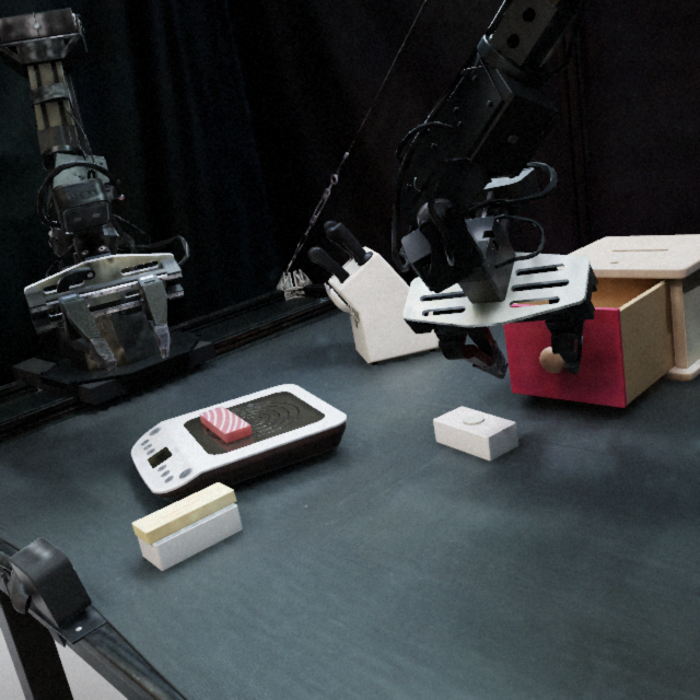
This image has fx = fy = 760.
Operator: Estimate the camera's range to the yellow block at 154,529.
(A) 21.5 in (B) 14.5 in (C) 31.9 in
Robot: (A) 21.5 in
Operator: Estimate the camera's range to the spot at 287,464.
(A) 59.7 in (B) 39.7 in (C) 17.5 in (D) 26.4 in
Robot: (D) 26.4 in
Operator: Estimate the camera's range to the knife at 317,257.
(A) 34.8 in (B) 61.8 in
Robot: (A) 34.8 in
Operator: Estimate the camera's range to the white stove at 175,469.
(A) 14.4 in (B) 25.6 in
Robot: (B) 25.6 in
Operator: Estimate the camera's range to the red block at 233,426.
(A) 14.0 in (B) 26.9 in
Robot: (B) 26.9 in
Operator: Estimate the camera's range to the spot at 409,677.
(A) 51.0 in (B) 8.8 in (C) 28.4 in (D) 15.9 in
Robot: (D) 15.9 in
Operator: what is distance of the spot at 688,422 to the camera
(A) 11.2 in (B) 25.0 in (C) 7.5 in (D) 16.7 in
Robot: (B) 25.0 in
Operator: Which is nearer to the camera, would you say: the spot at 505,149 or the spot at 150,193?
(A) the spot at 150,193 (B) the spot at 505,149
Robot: (B) the spot at 505,149
